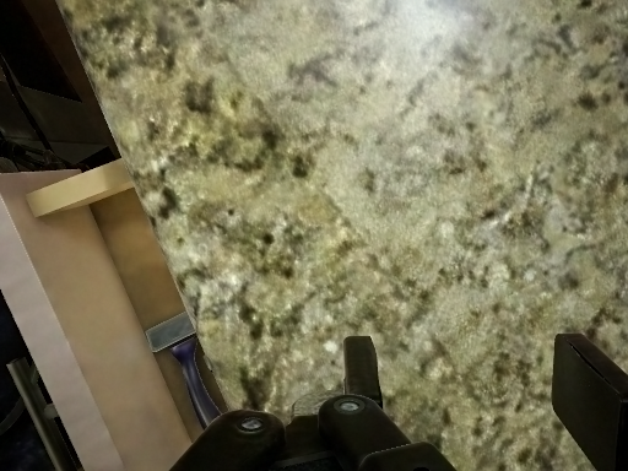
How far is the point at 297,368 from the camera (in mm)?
254

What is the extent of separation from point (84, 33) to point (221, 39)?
0.05 metres

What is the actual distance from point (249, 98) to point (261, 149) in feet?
0.06

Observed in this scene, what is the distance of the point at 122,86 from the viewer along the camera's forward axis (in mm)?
236

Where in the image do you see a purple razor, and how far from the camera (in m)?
[198,395], 0.390 m

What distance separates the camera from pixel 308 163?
0.800ft

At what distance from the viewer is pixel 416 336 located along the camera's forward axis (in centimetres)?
25.5

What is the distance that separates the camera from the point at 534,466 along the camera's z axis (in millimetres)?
266

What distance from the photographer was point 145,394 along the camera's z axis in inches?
14.46

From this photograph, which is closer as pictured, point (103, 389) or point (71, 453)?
point (103, 389)

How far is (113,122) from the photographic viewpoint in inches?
9.40

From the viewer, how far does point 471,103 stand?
0.804 feet

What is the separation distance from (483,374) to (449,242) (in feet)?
0.19

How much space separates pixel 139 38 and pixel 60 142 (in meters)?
0.59

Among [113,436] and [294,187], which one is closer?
[294,187]

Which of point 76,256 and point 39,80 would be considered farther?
point 39,80

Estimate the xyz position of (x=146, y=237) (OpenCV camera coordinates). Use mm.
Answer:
(-107, 1, 401)

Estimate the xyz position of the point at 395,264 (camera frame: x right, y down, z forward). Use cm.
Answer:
(3.3, 1.2, 25.1)
